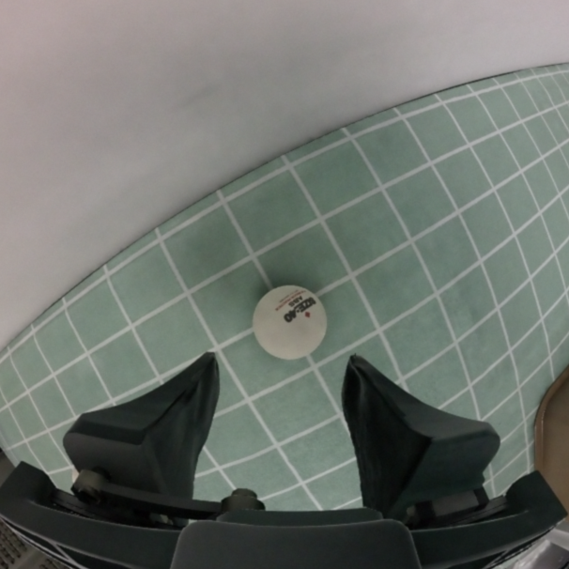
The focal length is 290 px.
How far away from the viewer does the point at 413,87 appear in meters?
0.16

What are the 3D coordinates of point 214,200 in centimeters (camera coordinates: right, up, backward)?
(-4.4, 5.4, -17.4)

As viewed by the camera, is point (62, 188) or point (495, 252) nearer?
point (62, 188)

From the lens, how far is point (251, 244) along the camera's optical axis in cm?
17.5

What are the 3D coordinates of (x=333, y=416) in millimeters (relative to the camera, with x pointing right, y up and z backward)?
(34, -88, -177)

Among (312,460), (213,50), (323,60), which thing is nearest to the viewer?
(213,50)

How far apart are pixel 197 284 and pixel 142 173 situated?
3.13 inches

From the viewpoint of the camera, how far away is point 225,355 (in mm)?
176

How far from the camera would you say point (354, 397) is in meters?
0.10

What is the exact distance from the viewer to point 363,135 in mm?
175

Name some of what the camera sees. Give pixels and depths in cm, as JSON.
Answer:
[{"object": "white table tennis ball", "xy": [298, 326], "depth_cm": 13.7}]

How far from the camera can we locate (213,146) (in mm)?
131

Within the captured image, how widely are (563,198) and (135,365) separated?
405 mm

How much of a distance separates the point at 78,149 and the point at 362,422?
0.14m

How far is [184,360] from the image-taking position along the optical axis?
176 mm

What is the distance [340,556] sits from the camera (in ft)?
0.06

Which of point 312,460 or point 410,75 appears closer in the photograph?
point 410,75

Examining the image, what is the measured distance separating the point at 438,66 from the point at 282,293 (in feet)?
0.62
